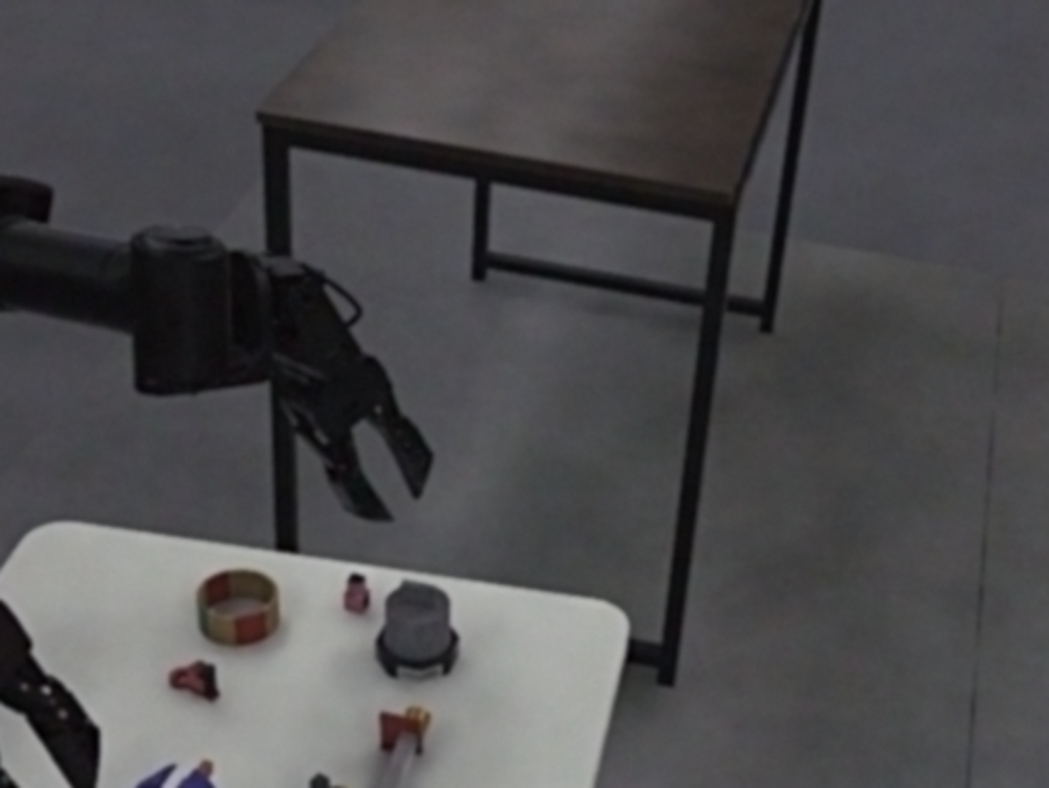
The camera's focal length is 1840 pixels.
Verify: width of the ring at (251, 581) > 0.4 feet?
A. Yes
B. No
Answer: B.
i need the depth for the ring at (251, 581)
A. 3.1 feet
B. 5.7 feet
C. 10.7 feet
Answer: B.
